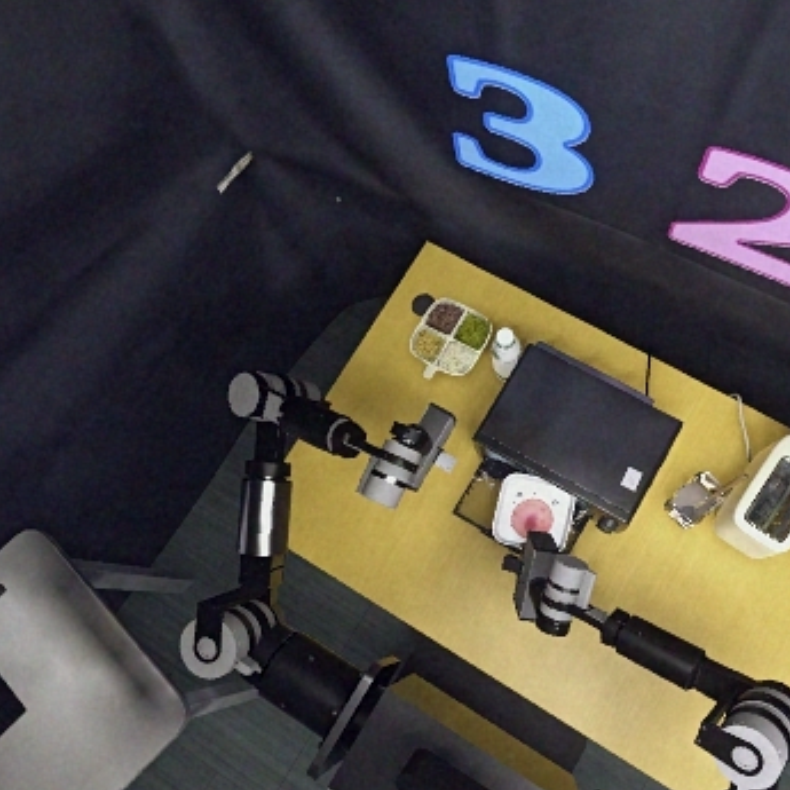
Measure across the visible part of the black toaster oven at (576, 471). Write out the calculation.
Real size: about 34.2 cm
Edges: (483, 420), (638, 505)
Size in the image = sqrt((638 - 483)^2 + (505 - 420)^2) = 177 px
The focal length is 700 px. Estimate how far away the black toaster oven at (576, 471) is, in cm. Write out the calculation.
Distance from the camera = focal length * real size / size in the image = 700 * 34.2 / 177 = 135.3 cm
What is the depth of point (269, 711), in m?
2.22
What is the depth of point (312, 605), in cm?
228.0
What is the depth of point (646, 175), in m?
1.17
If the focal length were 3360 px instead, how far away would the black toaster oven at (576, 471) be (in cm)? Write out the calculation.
Distance from the camera = focal length * real size / size in the image = 3360 * 34.2 / 177 = 649.2 cm
